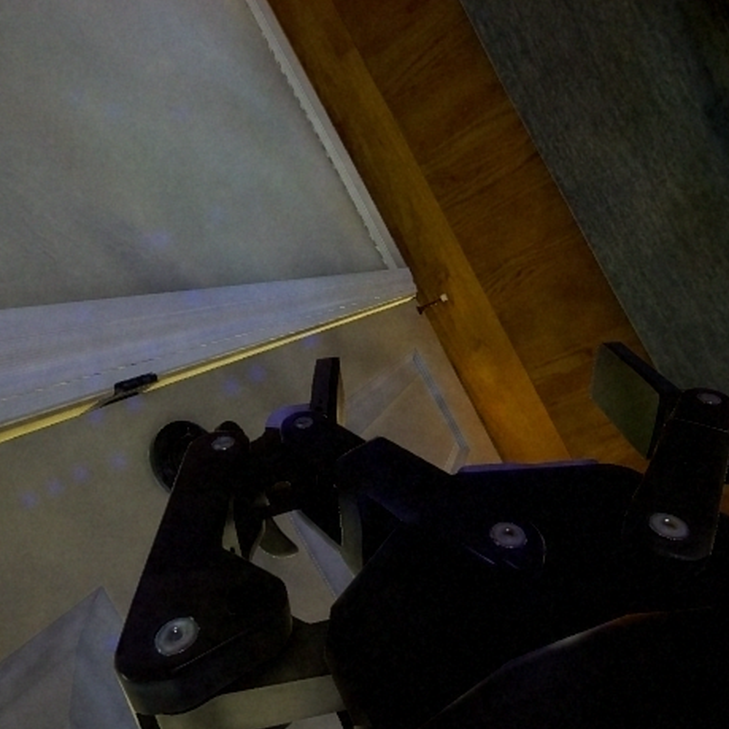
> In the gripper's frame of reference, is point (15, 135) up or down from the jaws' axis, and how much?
80 millimeters up
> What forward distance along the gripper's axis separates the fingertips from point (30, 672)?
6 millimeters
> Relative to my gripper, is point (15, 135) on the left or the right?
left
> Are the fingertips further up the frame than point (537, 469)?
yes
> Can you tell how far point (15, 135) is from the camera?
367 millimeters
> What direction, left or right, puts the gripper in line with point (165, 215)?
left
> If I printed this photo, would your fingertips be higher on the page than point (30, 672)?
yes
